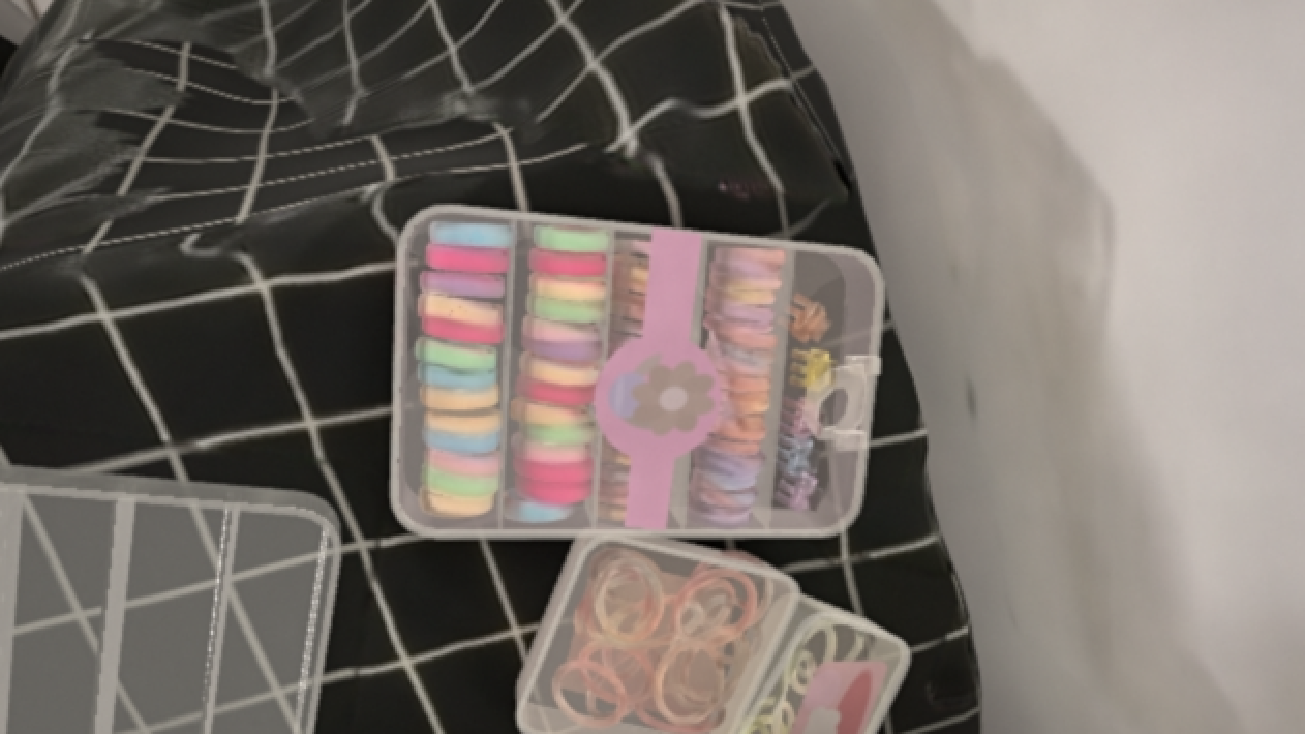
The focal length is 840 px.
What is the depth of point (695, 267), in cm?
20.1
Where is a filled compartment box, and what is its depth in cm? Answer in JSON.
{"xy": [623, 344], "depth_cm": 20.4}
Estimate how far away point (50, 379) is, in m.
0.190
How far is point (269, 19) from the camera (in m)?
0.348
